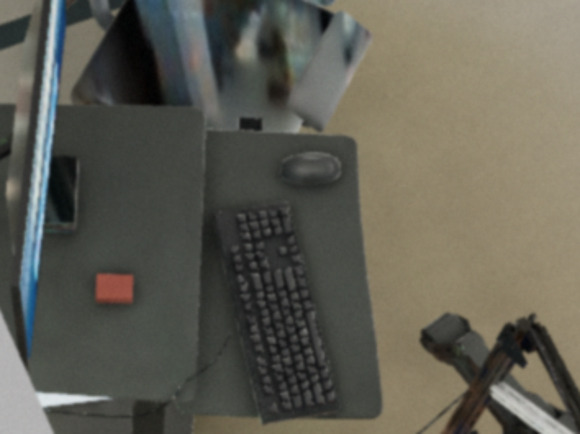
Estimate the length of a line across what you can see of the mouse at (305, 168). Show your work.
Physical size ≈ 12.1 cm
Opposite edges: (280, 168), (340, 168)
Size in pixels = 340 − 280 = 60 px
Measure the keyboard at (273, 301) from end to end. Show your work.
Physical size ≈ 43.4 cm
Opposite edges: (251, 208), (300, 417)
Size in pixels = √((300 − 251)² + (417 − 208)²) = 215 px
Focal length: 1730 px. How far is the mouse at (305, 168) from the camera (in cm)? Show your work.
Distance = focal length × physical size ÷ size in pixels = 1730 × 12.1 ÷ 60 = 348.9 cm
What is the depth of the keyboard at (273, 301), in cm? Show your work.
Distance = focal length × physical size ÷ size in pixels = 1730 × 43.4 ÷ 215 = 349.2 cm
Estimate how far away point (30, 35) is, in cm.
300.8
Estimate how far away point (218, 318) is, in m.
3.41
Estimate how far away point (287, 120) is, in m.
3.92
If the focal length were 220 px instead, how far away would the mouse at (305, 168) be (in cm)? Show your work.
Distance = focal length × physical size ÷ size in pixels = 220 × 12.1 ÷ 60 = 44.4 cm
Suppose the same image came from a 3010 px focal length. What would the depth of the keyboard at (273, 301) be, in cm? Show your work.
Distance = focal length × physical size ÷ size in pixels = 3010 × 43.4 ÷ 215 = 607.6 cm
